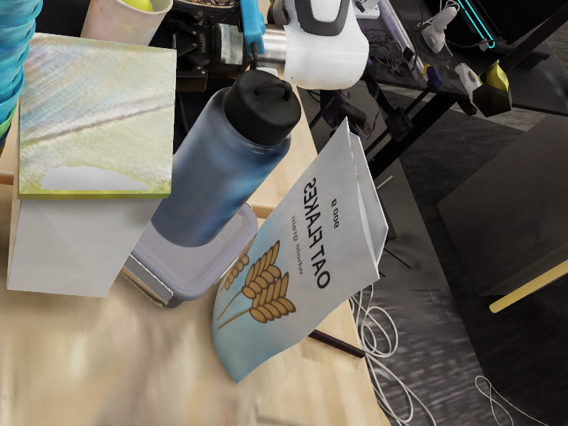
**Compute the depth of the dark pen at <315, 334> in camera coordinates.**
75.4 cm

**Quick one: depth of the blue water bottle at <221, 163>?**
55.9 cm

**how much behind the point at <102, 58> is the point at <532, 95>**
133.0 cm

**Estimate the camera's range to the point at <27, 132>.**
45.7 cm

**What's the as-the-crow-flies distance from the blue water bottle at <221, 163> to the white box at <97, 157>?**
12.5 cm

